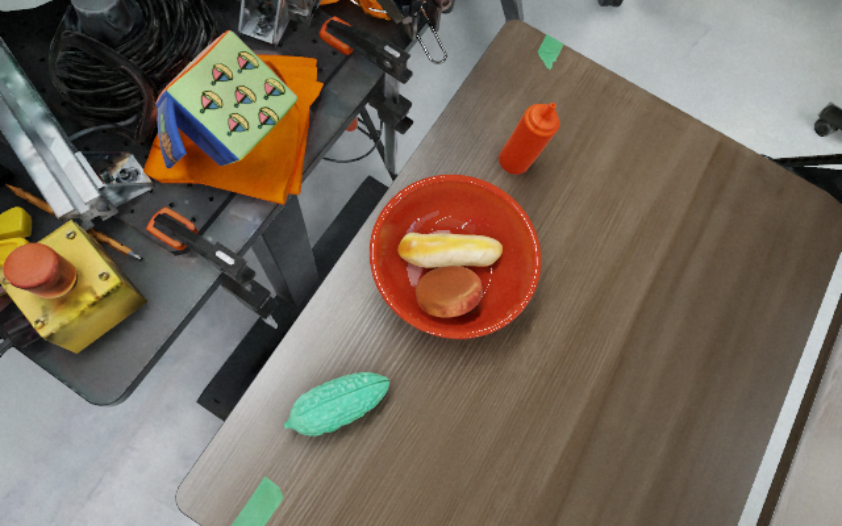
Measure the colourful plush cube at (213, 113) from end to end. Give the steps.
True size: about 12.2 cm
Edge pixels: (164, 163), (264, 63)
Size in pixels = sqrt((264 - 164)^2 + (163 - 63)^2) = 141 px
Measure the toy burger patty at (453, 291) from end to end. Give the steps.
True size: about 6.3 cm
Edge pixels: (415, 291), (482, 291)
Size in pixels = 482 - 415 = 67 px
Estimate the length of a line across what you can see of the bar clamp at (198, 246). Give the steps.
True size: about 15.9 cm
Edge pixels: (155, 213), (276, 307)
Size in pixels = sqrt((276 - 155)^2 + (307 - 213)^2) = 153 px
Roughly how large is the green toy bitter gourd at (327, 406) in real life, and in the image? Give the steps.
True size: about 9.8 cm
Edge pixels: (284, 427), (388, 379)
Size in pixels = sqrt((388 - 284)^2 + (427 - 379)^2) = 115 px
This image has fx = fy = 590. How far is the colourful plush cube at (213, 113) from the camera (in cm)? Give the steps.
Distance = focal length * true size / size in pixels = 590 * 12.2 / 141 = 51.0 cm
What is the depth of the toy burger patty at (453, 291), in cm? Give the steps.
Distance = focal length * true size / size in pixels = 590 * 6.3 / 67 = 55.5 cm
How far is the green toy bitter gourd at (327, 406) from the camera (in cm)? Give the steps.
Distance = focal length * true size / size in pixels = 590 * 9.8 / 115 = 50.3 cm
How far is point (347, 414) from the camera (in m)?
0.515
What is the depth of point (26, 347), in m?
0.516
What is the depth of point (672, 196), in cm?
64.8
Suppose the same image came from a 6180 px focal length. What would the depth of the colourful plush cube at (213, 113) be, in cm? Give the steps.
Distance = focal length * true size / size in pixels = 6180 * 12.2 / 141 = 534.7 cm
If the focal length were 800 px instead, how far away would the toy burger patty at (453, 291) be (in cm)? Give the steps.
Distance = focal length * true size / size in pixels = 800 * 6.3 / 67 = 75.2 cm
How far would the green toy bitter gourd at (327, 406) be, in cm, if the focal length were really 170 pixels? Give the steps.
Distance = focal length * true size / size in pixels = 170 * 9.8 / 115 = 14.5 cm
